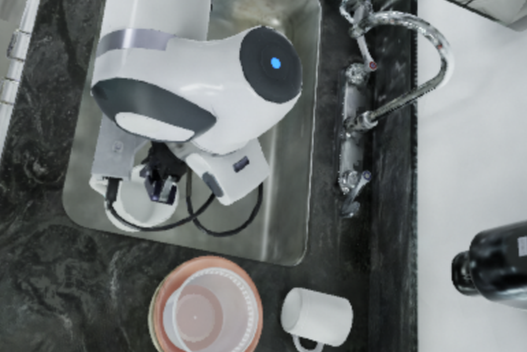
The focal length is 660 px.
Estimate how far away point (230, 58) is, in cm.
55.1
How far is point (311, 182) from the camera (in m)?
1.101
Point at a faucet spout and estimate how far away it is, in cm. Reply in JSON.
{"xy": [430, 86], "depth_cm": 96.6}
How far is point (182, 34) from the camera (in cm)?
57.0
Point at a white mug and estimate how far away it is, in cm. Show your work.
Position in the image: (318, 311)
Edges: (280, 316), (348, 332)
Apparent span = √((348 - 280)² + (332 - 316)²) = 70 px
Real span ≈ 10.2 cm
Depth = focal length × real span / apparent span = 660 × 10.2 / 70 = 96.2 cm
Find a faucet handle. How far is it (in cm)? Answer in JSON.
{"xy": [345, 212], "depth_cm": 99.0}
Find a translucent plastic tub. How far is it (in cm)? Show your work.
Position in the image: (204, 300)
Edges: (181, 349), (246, 283)
Apparent span = √((246 - 181)² + (349 - 283)²) = 93 px
Real span ≈ 12.1 cm
Depth = focal length × real span / apparent span = 660 × 12.1 / 93 = 85.9 cm
